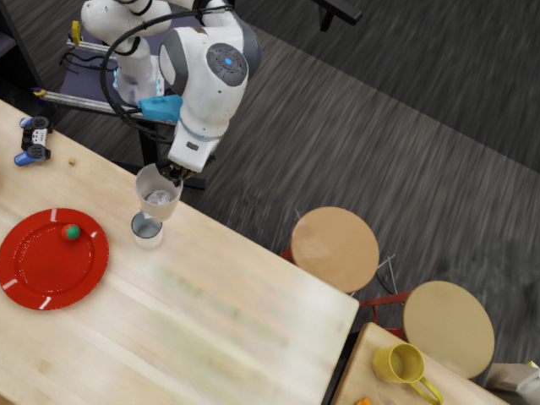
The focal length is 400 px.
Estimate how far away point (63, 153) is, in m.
1.116
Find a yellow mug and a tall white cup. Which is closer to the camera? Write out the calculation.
Yellow mug: pixel (401, 356), depth ≈ 99.9 cm
Tall white cup: pixel (158, 203), depth ≈ 90.5 cm
Depths: 90.5 < 99.9
Answer: tall white cup
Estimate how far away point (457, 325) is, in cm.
139.9
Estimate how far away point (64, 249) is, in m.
1.003
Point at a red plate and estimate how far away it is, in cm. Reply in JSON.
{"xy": [44, 259], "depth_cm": 98.6}
